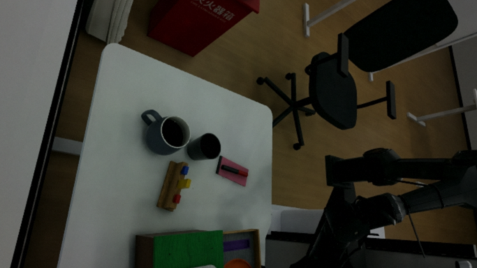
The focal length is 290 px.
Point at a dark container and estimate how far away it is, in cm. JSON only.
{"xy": [197, 151], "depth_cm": 74.0}
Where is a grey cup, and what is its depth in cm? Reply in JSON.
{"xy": [156, 139], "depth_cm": 66.4}
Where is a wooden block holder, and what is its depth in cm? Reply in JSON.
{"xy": [176, 183], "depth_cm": 69.7}
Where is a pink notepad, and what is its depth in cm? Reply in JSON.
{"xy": [221, 172], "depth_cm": 83.8}
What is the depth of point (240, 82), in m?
2.049
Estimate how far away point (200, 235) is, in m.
0.632
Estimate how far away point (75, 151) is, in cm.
127.0
